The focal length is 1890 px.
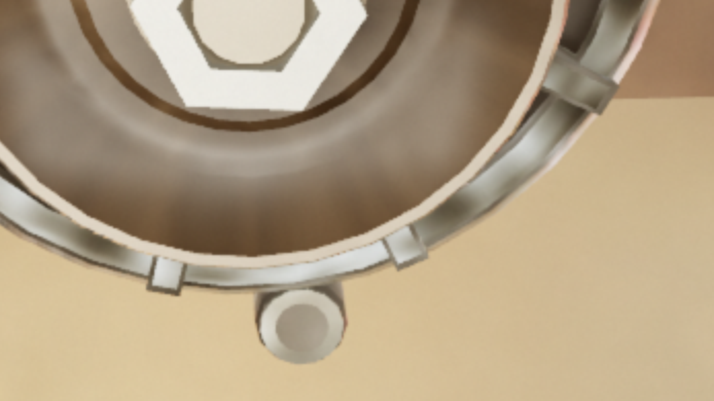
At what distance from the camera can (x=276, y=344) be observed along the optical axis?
28.0cm

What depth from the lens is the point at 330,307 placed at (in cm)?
27.8

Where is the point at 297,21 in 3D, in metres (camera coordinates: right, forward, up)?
(-0.006, 0.200, 0.019)

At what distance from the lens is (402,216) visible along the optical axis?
0.227 meters

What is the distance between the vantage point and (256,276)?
0.888 feet

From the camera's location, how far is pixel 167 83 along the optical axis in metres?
0.221

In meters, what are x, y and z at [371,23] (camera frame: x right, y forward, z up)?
(0.002, 0.220, 0.021)

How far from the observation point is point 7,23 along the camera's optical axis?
0.218 meters

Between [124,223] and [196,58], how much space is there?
0.033m

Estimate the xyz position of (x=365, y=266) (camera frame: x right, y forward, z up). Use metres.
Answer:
(0.001, 0.272, -0.009)

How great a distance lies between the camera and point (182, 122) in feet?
0.738

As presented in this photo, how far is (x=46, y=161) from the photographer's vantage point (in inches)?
8.76

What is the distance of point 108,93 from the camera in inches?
8.78
